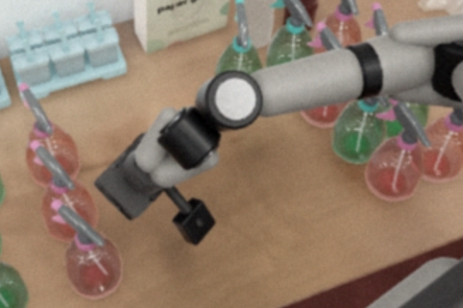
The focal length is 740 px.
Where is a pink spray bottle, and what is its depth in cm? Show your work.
Location: (88, 277)
Opposite edges: (66, 274), (121, 257)
Apparent size = √((121 − 66)² + (274 − 257)²) = 58 px
Physical size ≈ 8.4 cm
Depth = focal length × physical size / apparent size = 740 × 8.4 / 58 = 107.2 cm
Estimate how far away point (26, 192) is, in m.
1.248
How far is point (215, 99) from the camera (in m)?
0.784
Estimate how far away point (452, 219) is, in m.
1.201
